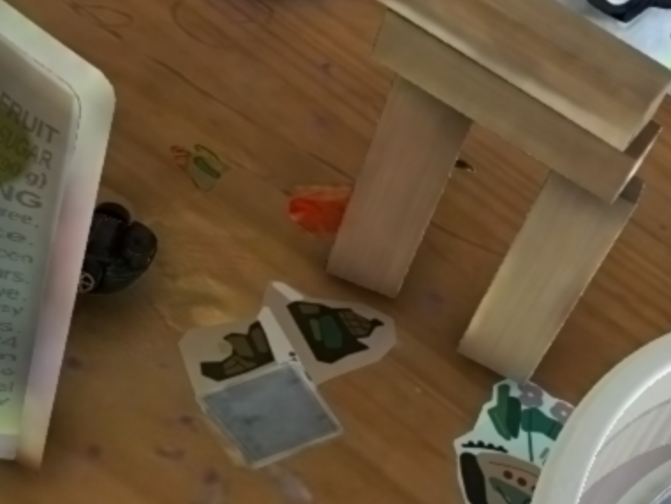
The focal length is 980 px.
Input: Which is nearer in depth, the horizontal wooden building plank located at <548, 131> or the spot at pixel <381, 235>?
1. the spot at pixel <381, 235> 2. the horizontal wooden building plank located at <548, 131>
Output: 2.
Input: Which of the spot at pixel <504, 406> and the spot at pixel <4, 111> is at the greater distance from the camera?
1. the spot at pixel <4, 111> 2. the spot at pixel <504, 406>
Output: 2.
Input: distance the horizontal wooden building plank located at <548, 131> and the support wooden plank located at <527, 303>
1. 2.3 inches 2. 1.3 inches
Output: 1.
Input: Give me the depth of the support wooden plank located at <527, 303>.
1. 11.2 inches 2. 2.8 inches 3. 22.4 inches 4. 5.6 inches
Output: 1.
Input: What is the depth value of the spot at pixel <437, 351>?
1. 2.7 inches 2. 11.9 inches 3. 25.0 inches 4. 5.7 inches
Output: 2.
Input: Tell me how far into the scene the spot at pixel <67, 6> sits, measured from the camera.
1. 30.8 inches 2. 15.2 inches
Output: 2.
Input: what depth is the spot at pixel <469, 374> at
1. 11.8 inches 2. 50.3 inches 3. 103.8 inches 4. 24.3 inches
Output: 1.
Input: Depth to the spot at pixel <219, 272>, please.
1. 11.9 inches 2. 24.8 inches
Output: 1.
